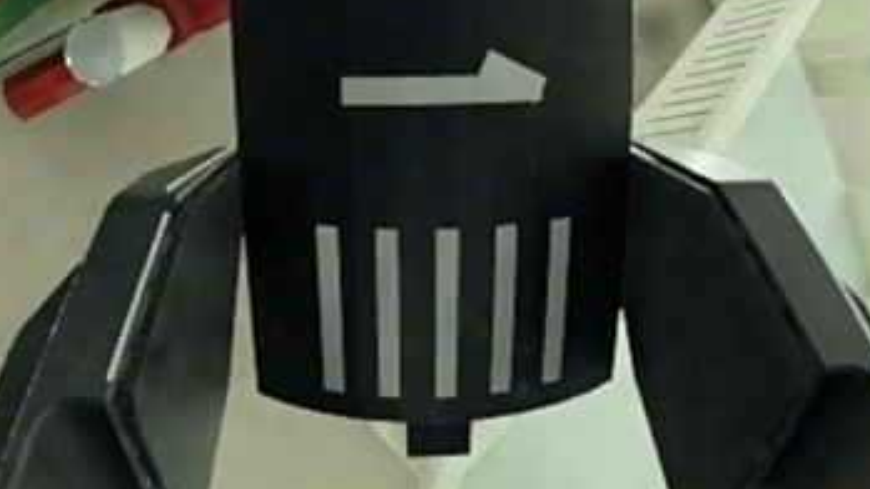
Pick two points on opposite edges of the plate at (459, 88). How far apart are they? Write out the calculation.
True size ≈ 4.9 cm
Edges: (236, 159), (630, 159)
Size in the image = 630 − 236 = 394 px
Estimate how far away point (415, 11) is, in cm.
8.0
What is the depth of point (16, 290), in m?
0.251
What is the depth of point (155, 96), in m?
0.268
